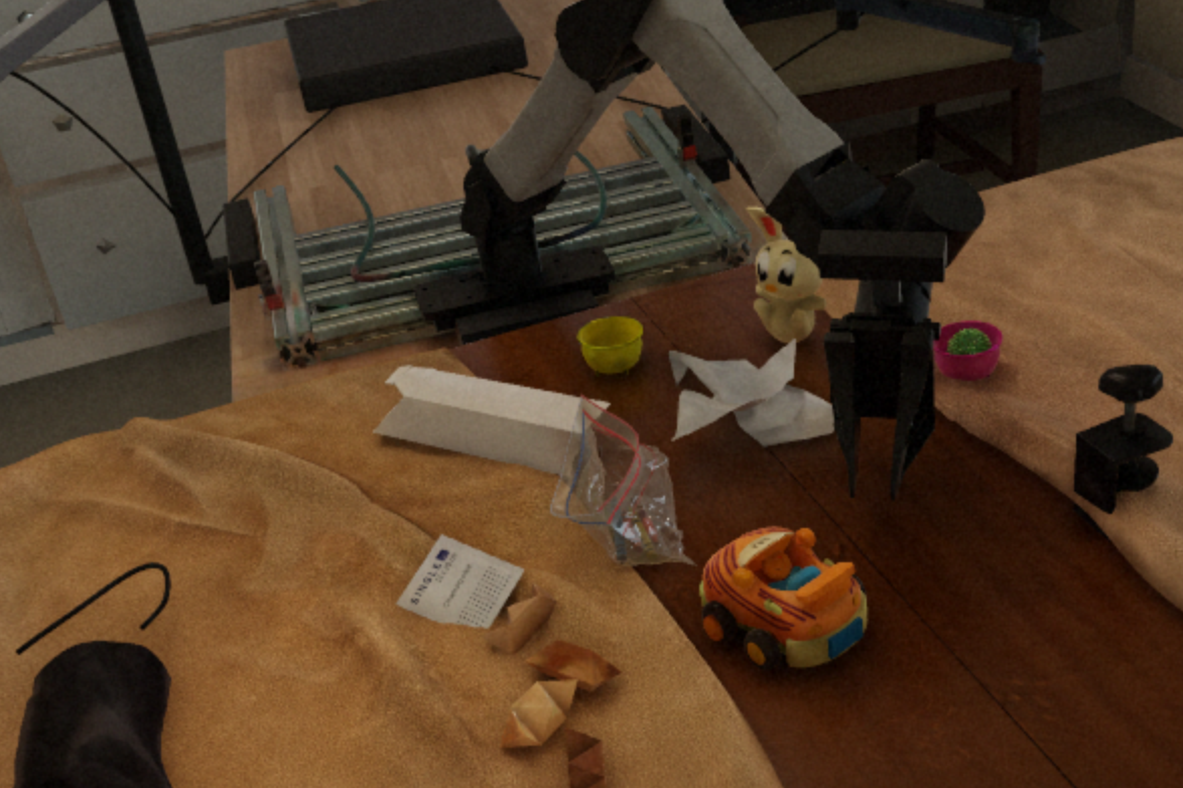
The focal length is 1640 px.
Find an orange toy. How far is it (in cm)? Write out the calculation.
Position in the image: (770, 603)
Edges: (703, 605), (864, 589)
Span in pixels = √((864 − 703)² + (605 − 589)²) = 162 px
Actual span ≈ 11.2 cm
Depth = focal length × actual span ÷ span in pixels = 1640 × 11.2 ÷ 162 = 113.4 cm
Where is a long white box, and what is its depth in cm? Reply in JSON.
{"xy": [502, 426], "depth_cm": 135.8}
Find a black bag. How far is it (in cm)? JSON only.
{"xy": [89, 770], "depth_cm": 100.4}
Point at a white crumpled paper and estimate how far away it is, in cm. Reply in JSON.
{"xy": [780, 420], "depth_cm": 138.4}
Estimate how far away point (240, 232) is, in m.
1.89
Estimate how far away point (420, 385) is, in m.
1.40
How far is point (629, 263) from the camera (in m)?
1.70
